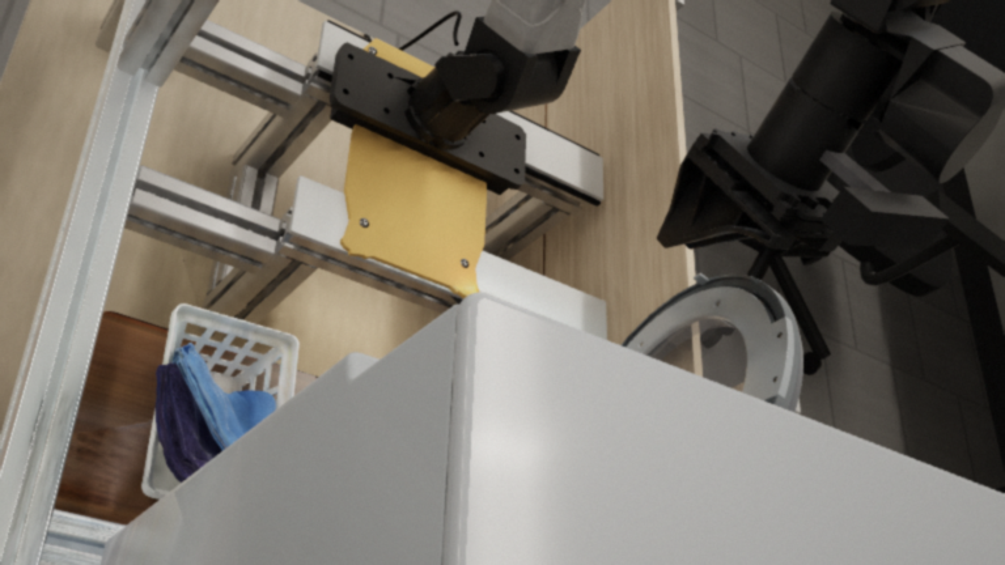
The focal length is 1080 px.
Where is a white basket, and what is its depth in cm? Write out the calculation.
Pixel: (194, 314)
Opposite edges: (167, 337), (295, 374)
Size in the image = sqrt((295 - 167)^2 + (374 - 337)^2) = 133 px
Actual size ≈ 10.3 cm
Depth = focal length * actual size / size in the image = 1080 * 10.3 / 133 = 83.6 cm
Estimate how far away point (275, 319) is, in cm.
107.8
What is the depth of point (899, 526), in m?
0.503
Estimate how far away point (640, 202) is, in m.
1.059
